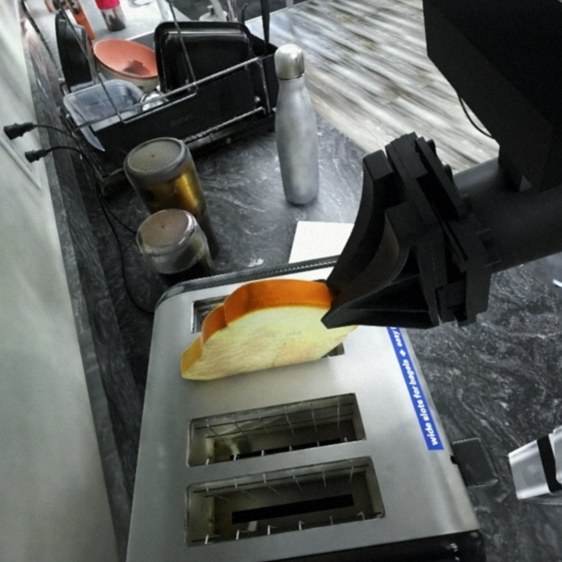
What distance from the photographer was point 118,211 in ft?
2.46

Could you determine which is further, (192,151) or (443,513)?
(192,151)

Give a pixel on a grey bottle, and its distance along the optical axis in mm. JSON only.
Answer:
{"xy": [287, 125], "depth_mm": 556}

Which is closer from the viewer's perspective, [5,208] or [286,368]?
[286,368]

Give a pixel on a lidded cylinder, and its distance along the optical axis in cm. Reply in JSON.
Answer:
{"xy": [164, 232], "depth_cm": 43.1}

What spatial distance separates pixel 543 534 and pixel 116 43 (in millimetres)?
1110

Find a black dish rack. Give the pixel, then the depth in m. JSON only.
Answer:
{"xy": [234, 108], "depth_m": 0.767}

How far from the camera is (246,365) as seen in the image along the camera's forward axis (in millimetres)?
285

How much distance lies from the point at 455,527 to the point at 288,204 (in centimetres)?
57.2

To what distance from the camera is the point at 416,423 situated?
25.9cm

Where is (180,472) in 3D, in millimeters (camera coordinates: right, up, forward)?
(-73, -140, 257)

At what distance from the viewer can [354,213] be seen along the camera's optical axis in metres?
0.66

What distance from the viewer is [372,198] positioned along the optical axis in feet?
0.58

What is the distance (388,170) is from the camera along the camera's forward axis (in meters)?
0.17

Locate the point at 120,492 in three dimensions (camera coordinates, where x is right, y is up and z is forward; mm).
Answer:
(-150, -198, 330)

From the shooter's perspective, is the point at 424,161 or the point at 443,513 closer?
the point at 424,161

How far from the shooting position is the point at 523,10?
110mm

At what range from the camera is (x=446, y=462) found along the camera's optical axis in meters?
0.25

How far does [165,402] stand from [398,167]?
251 mm

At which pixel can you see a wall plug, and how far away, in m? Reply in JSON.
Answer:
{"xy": [16, 127], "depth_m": 0.539}

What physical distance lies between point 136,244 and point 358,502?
576 millimetres
